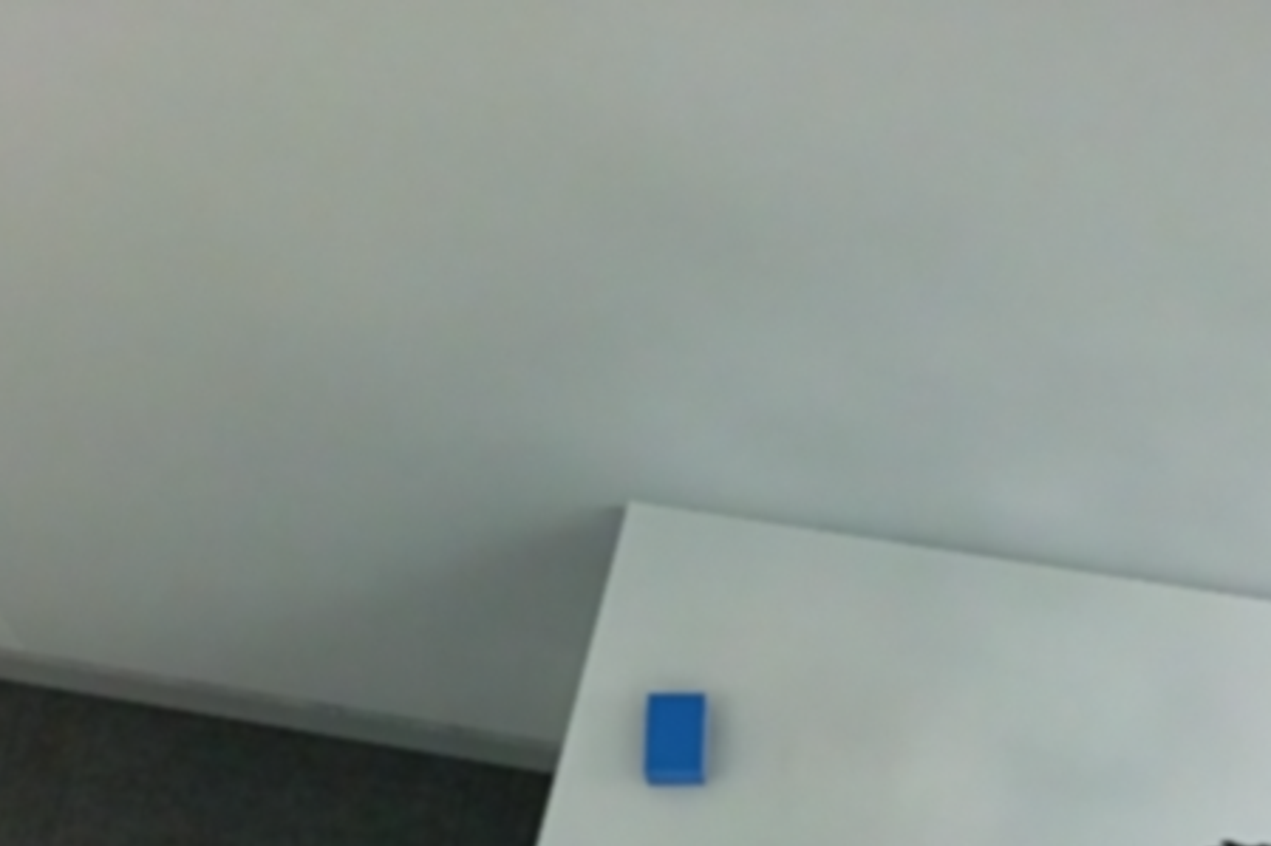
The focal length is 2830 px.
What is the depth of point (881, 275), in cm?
255.7
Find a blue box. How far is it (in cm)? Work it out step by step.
Pixel: (663, 714)
Edge pixels: (675, 693), (675, 785)
Span in pixels = 785 - 693 = 92 px
True span ≈ 9.6 cm
Distance = focal length × true span / span in pixels = 2830 × 9.6 / 92 = 295.3 cm
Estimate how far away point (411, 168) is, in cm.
256.6
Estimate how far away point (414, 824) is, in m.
3.74
